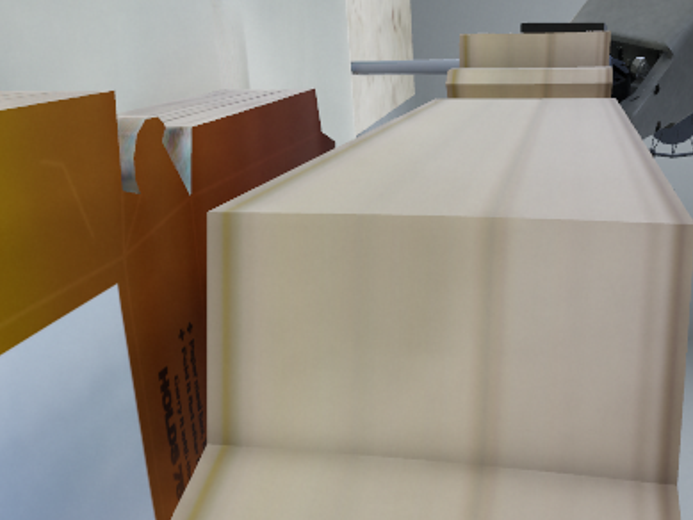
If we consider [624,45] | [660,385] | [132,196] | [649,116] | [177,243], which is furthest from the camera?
[624,45]

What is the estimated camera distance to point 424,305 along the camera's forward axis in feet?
0.23

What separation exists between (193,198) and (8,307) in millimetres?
95

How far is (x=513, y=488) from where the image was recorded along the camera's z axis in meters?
0.07

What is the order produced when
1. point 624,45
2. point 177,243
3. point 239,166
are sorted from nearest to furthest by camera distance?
point 177,243, point 239,166, point 624,45

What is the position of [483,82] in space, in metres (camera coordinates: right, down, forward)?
(0.037, -0.047, 0.210)

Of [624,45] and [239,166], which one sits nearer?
[239,166]

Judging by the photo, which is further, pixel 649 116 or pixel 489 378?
pixel 649 116

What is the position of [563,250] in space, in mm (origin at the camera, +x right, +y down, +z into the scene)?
(19, -1, 66)

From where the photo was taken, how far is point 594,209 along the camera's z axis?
0.226 feet

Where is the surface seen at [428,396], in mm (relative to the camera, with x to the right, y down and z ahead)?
(7, 12, 69)

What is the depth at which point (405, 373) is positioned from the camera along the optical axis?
70 millimetres

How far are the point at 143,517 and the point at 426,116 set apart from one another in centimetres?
15.3

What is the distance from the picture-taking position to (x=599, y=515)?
6.2 centimetres

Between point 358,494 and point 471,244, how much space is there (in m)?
0.02

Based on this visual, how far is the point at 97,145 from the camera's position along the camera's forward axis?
0.685 feet

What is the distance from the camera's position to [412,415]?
0.07 metres

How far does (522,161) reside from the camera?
0.318 ft

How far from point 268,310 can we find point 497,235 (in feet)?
0.07

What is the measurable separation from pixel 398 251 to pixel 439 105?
114 mm

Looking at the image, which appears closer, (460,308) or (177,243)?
(460,308)

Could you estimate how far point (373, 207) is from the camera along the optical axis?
0.07 metres
